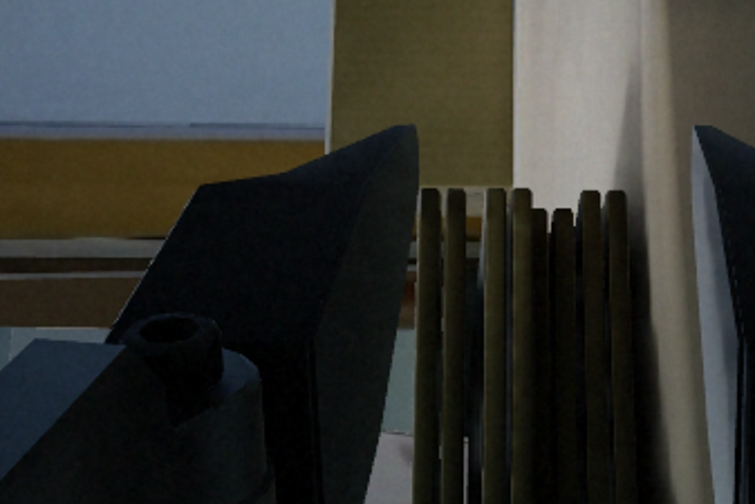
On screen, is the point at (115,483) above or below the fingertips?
Below
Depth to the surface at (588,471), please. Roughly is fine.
22 cm
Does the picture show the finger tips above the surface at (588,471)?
Yes
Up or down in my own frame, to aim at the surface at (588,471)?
Down
